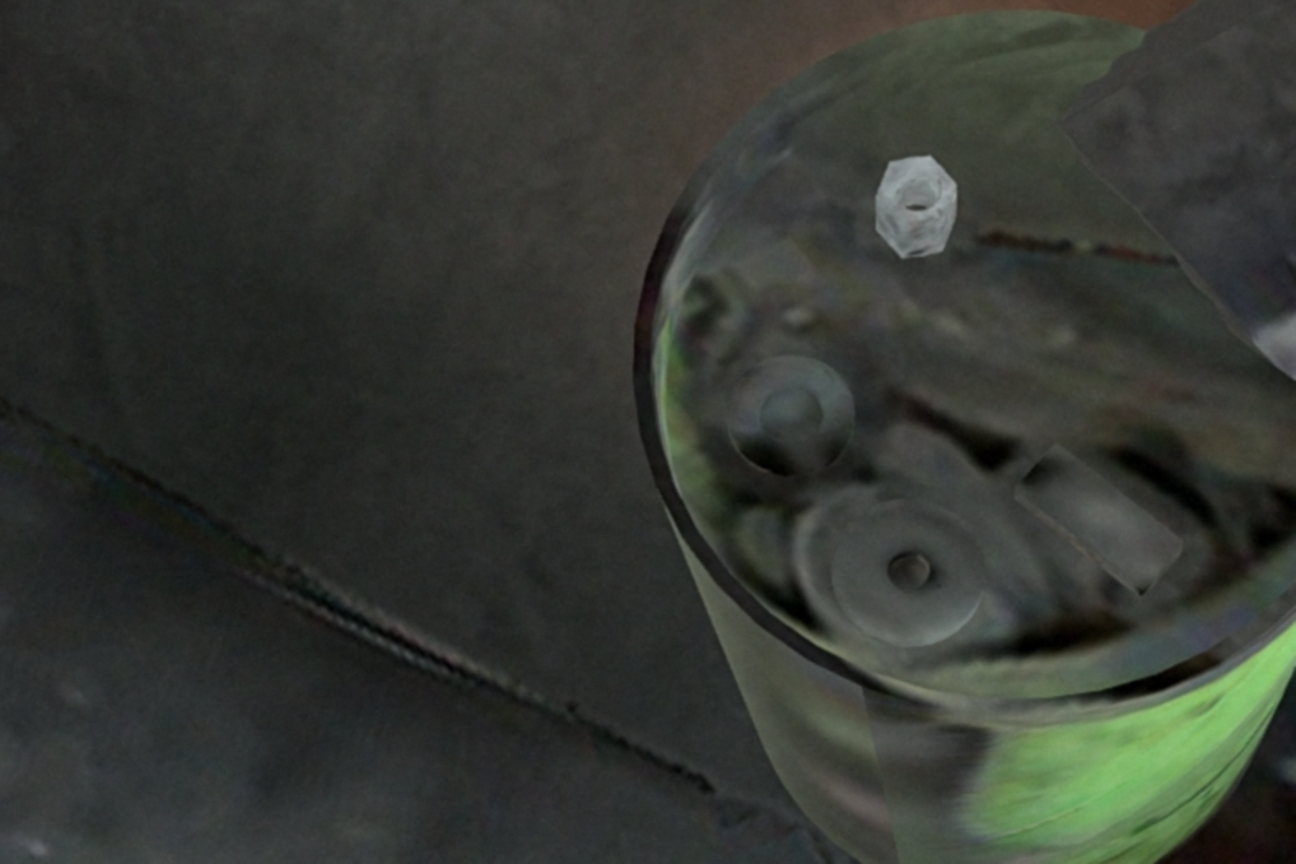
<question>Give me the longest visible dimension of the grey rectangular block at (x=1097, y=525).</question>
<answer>0.2 feet</answer>
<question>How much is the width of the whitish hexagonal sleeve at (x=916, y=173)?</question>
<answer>0.1 feet</answer>
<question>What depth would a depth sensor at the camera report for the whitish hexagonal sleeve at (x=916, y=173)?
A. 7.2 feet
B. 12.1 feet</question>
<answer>A.</answer>
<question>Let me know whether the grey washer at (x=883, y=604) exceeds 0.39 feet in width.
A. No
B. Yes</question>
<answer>A.</answer>
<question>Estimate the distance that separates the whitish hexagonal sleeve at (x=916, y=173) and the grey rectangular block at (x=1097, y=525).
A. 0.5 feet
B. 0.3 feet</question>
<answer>A.</answer>
